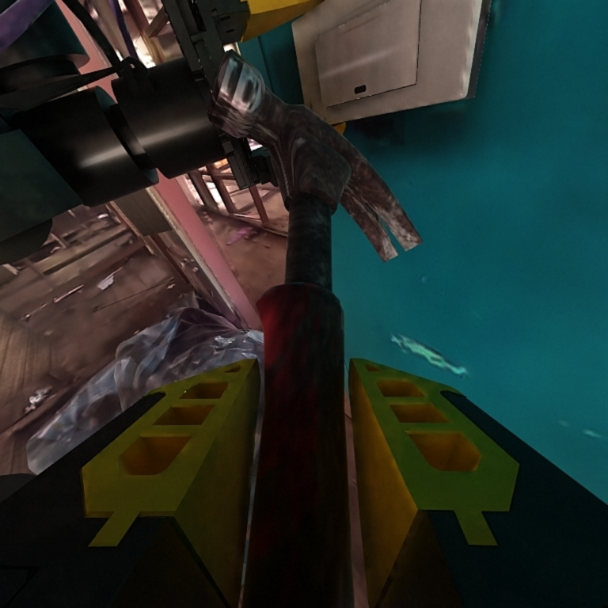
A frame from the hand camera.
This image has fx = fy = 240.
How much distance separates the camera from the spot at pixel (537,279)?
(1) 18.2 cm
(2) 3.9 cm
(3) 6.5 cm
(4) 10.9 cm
1
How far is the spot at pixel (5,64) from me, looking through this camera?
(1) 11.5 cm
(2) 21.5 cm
1
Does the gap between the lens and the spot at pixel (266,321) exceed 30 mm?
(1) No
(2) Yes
2
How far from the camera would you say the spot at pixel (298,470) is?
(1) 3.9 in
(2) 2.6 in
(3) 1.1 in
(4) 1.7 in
2
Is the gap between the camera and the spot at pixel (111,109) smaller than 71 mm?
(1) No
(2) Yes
1
